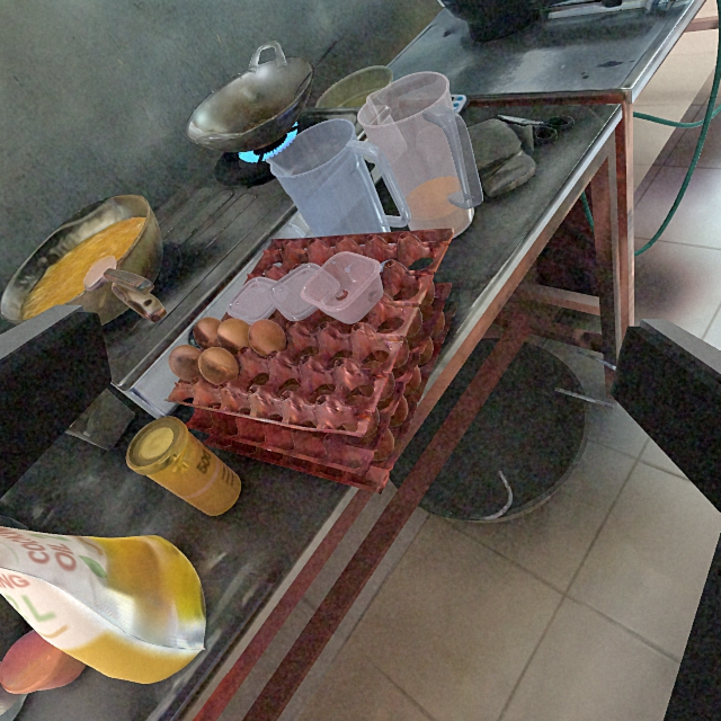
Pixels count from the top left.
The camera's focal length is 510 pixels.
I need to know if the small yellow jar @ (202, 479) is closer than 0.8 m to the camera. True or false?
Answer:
true
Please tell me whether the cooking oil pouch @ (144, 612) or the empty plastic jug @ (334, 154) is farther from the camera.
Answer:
empty plastic jug
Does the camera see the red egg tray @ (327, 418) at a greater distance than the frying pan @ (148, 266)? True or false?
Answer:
false
